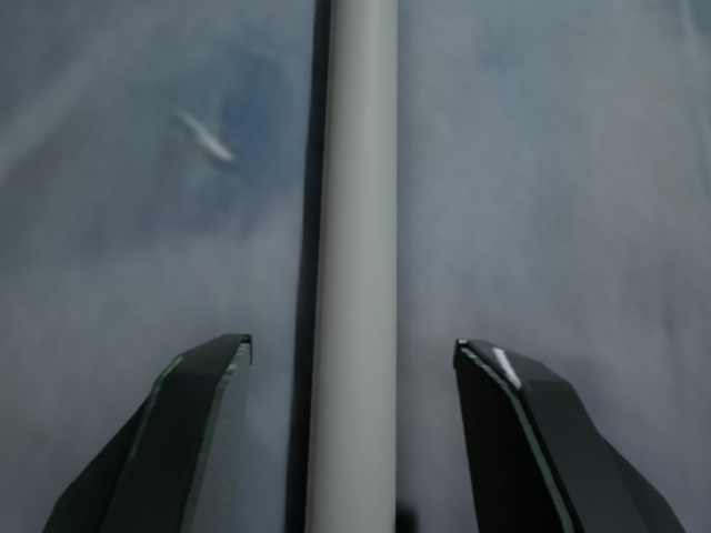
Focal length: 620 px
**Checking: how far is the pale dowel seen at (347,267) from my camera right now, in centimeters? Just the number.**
11.9

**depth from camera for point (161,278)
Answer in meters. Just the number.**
0.133

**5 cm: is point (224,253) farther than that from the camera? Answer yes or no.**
Yes

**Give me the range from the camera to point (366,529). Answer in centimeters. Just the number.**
10.3

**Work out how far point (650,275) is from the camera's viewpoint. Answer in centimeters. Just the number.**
14.0

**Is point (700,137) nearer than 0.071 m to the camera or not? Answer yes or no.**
No

